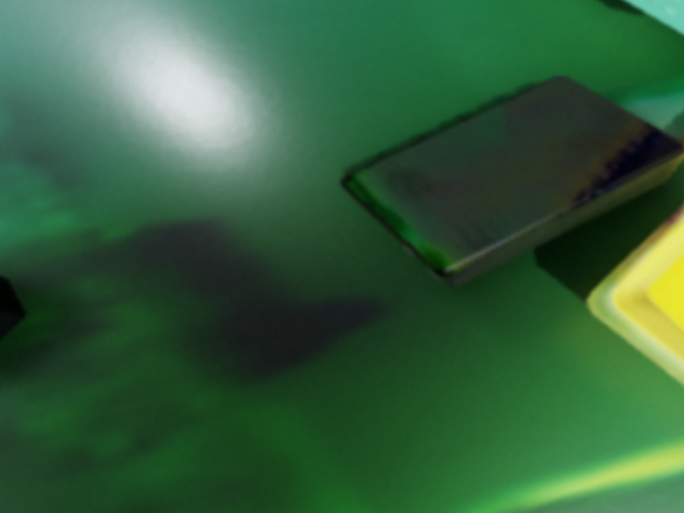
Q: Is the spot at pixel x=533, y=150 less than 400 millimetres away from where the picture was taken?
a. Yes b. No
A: a
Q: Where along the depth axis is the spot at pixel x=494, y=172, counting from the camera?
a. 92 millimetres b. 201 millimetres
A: b
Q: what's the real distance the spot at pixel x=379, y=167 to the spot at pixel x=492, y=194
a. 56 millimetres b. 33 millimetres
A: a
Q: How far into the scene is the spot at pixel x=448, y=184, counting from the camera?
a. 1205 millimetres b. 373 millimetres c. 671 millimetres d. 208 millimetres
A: d
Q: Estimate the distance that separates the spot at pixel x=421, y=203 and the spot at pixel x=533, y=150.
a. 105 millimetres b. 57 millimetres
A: b
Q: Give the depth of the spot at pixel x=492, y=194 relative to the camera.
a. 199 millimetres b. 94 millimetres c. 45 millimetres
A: a
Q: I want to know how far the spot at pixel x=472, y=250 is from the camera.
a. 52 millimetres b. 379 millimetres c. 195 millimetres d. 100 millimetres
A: c
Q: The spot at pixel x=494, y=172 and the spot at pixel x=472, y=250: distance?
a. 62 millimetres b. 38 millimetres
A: b
